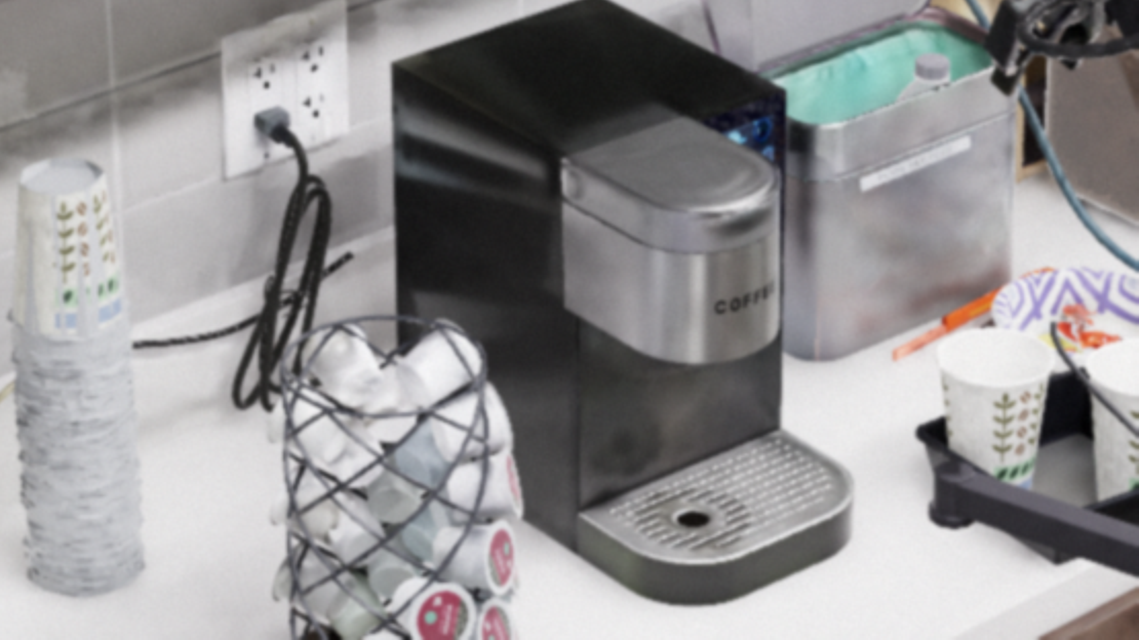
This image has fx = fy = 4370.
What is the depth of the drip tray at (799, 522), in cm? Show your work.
Physical span ~ 20.6 cm
Edges: (607, 576), (851, 475)
Span in the image = sqrt((851 - 607)**2 + (576 - 475)**2) = 264 px
Depth = focal length * physical span / span in the image = 4370 * 20.6 / 264 = 341.0 cm
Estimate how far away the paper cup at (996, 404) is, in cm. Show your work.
Physical span ~ 7.7 cm
Edges: (942, 394), (1042, 413)
Span in the image = sqrt((1042 - 942)**2 + (413 - 394)**2) = 102 px
Depth = focal length * physical span / span in the image = 4370 * 7.7 / 102 = 329.9 cm
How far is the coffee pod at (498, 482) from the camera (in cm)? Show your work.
Physical span ~ 4.5 cm
Edges: (498, 451), (498, 516)
Span in the image = 516 - 451 = 65 px
Depth = focal length * physical span / span in the image = 4370 * 4.5 / 65 = 302.5 cm
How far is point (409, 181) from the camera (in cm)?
331.3
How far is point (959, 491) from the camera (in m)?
2.812
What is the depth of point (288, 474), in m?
2.998
